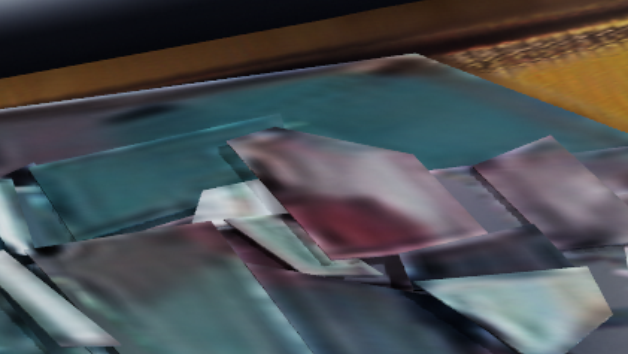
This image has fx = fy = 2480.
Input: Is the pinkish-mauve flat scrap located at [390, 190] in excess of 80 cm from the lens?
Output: No.
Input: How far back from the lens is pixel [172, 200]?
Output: 52.4 cm.
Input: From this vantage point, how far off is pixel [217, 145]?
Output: 53.9 cm.
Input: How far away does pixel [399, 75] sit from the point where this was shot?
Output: 56.5 cm.
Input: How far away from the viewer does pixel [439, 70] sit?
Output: 56.6 cm.
